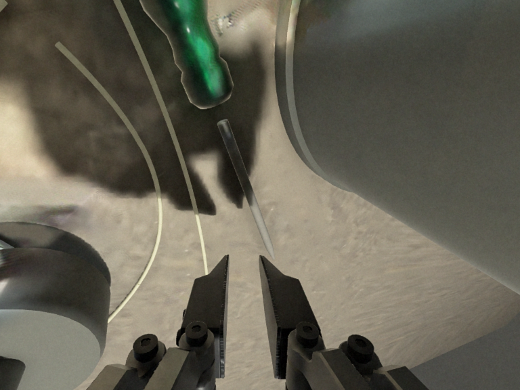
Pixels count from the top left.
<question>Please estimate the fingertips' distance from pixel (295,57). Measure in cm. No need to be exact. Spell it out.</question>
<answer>eleven centimetres</answer>
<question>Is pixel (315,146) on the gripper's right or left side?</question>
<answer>right</answer>
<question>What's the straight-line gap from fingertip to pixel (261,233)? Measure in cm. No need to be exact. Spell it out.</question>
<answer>four centimetres</answer>
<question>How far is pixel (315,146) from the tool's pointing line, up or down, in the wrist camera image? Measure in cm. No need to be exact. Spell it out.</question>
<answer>up six centimetres</answer>
